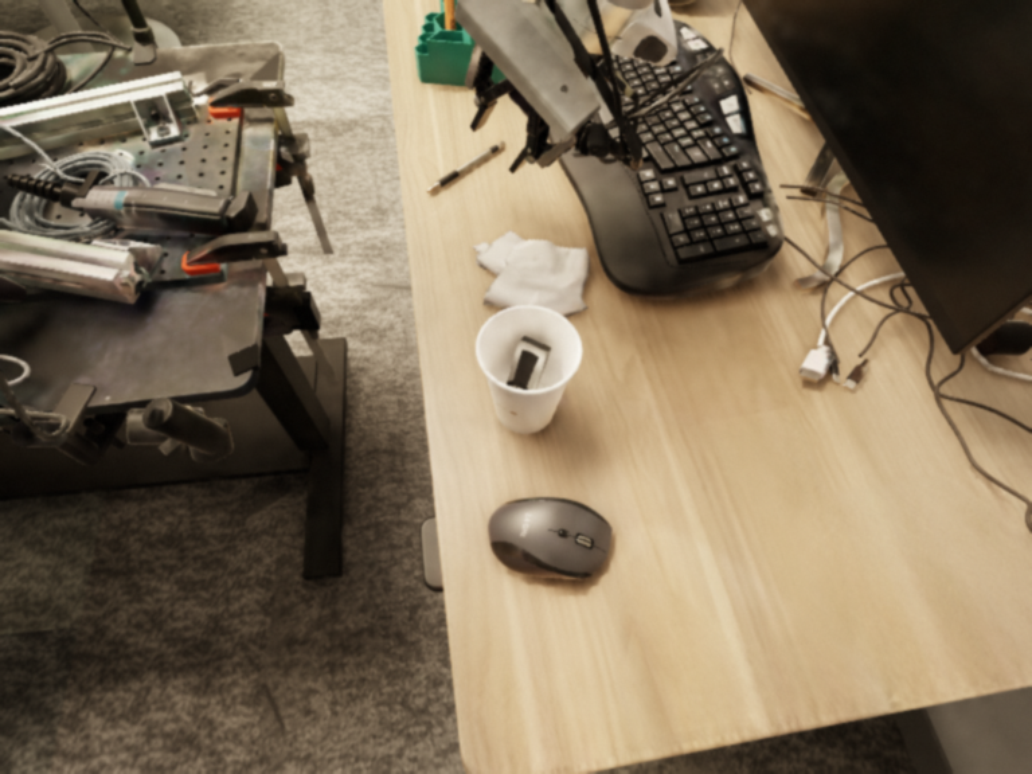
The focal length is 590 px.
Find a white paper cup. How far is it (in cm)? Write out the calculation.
Pixel: (499, 337)
Opposite edges: (496, 412), (550, 309)
Size in the image = √((550 − 496)² + (412 − 309)²) = 116 px
True size ≈ 11.0 cm
Distance from the camera = focal length × true size ÷ size in the image = 590 × 11.0 ÷ 116 = 55.9 cm
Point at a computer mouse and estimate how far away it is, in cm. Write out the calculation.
Pixel: (581, 528)
Opposite edges: (488, 533), (609, 541)
Size in the image = √((609 − 488)² + (541 − 533)²) = 121 px
True size ≈ 10.5 cm
Distance from the camera = focal length × true size ÷ size in the image = 590 × 10.5 ÷ 121 = 51.2 cm
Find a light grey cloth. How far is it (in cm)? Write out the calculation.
Pixel: (563, 277)
Opposite edges: (477, 264), (585, 281)
Size in the image = √((585 − 477)² + (281 − 264)²) = 109 px
True size ≈ 12.5 cm
Distance from the camera = focal length × true size ÷ size in the image = 590 × 12.5 ÷ 109 = 67.7 cm
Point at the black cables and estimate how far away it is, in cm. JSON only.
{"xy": [978, 468], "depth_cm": 55.0}
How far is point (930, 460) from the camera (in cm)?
56.6
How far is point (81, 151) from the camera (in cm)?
72.6
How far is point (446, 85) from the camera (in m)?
0.837
